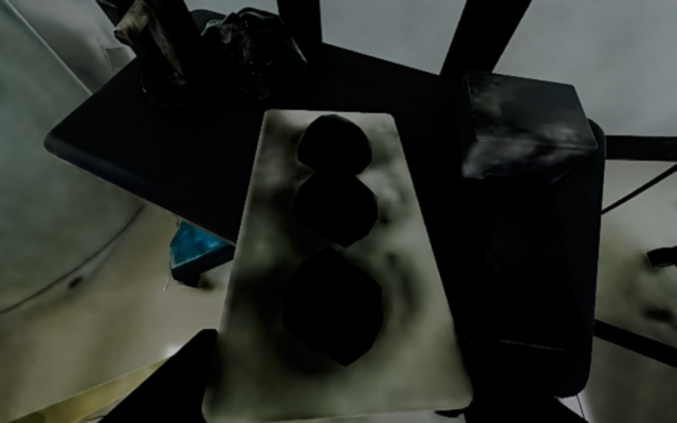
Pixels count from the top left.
I want to know the distance between the gripper fingertips and the black cylinder at 177,48.
[1] 262 mm
[2] 124 mm
[1]
In image space from the wrist cam, does the gripper go up or down toward the dark rectangular box at 518,142?
[1] down
[2] up
[2]
how much left or right till im lined up with the dark rectangular box at 518,142
[1] right: 129 mm
[2] left: 129 mm
[1]
